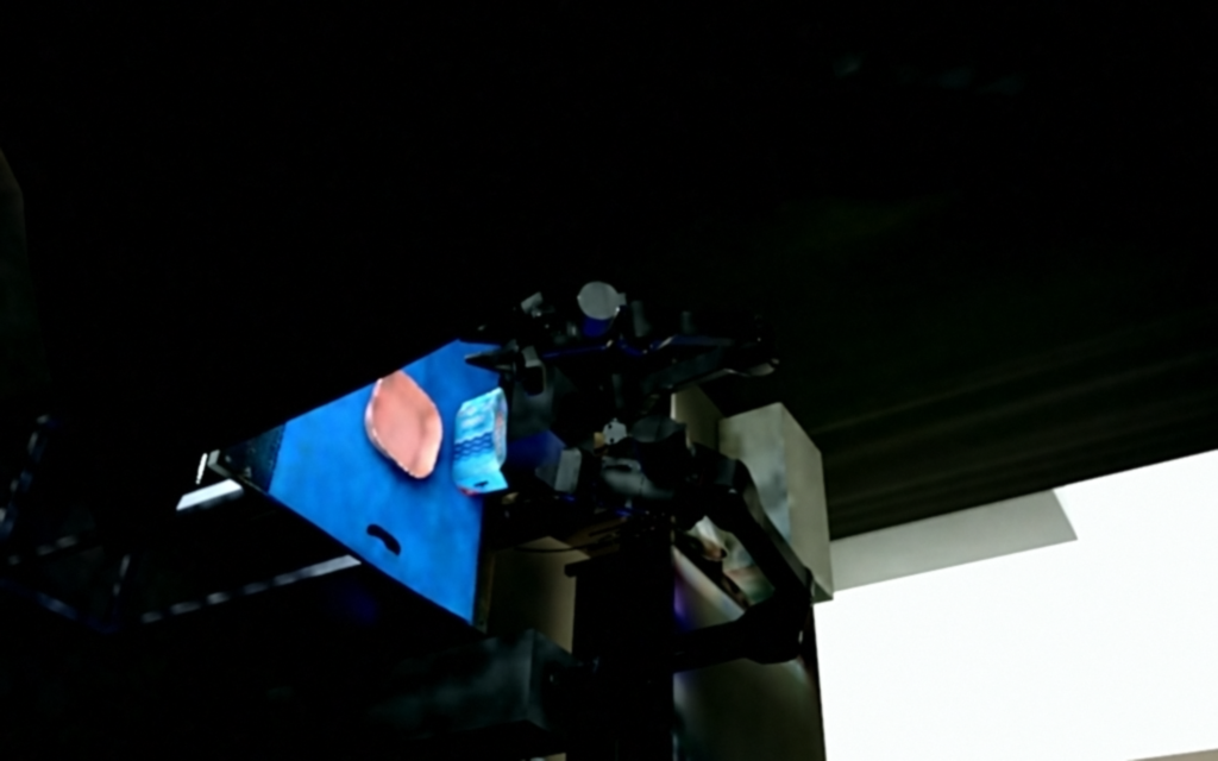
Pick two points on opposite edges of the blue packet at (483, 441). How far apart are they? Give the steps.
Actual size ≈ 7.6 cm
Edges: (454, 442), (505, 441)
Size in the image = √((505 - 454)² + (442 - 441)²) = 51 px
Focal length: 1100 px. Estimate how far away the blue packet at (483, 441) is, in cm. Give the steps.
Distance = focal length · actual size / size in the image = 1100 · 7.6 / 51 = 163.9 cm
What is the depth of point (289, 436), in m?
1.31
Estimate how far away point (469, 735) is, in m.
1.62
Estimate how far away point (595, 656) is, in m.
1.63
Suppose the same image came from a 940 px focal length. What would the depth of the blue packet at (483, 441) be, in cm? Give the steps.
Distance = focal length · actual size / size in the image = 940 · 7.6 / 51 = 140.1 cm
